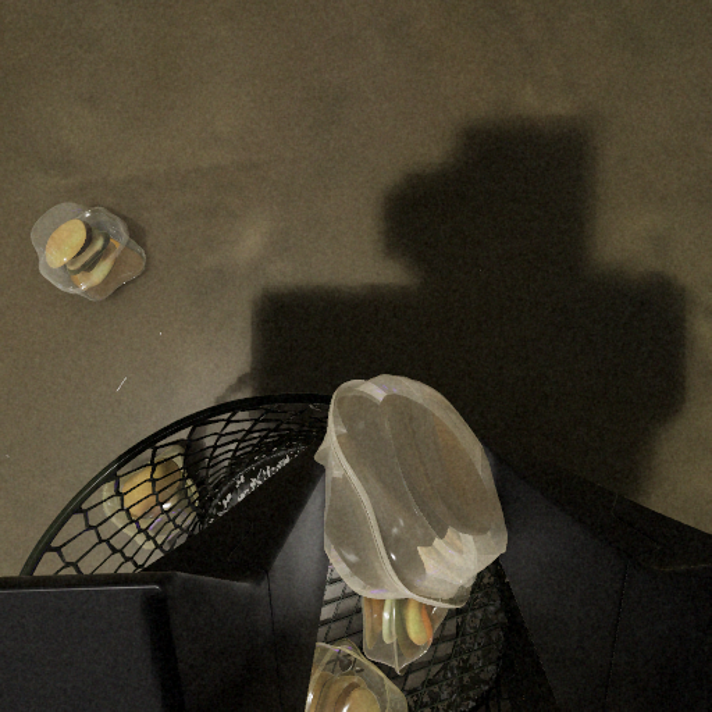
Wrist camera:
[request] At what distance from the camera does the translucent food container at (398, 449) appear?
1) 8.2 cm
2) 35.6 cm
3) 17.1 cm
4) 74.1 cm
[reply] 1) 8.2 cm
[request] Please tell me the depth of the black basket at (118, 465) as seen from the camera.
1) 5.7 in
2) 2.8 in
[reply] 1) 5.7 in
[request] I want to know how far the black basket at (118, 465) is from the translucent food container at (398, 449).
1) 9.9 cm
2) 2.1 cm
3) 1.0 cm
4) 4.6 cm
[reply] 1) 9.9 cm
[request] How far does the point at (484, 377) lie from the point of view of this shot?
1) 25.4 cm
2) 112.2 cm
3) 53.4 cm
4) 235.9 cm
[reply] 1) 25.4 cm
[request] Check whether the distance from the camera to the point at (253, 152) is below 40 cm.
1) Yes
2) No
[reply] 1) Yes
